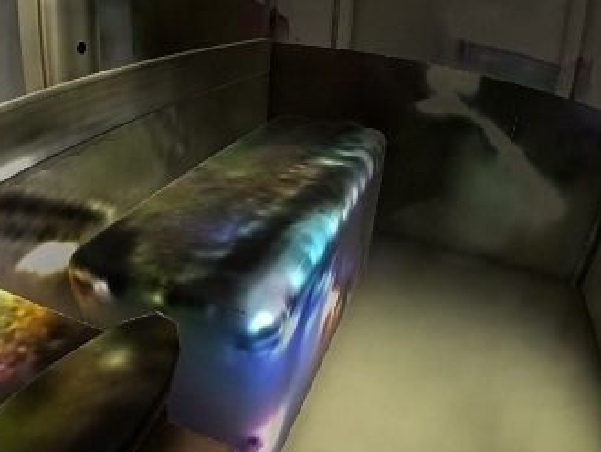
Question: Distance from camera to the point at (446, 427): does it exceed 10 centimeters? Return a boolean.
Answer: true

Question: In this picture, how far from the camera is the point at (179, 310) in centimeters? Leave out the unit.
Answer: 13.8

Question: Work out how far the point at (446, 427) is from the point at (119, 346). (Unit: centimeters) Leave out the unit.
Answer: 19.6

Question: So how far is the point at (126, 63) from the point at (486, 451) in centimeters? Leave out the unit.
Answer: 30.0

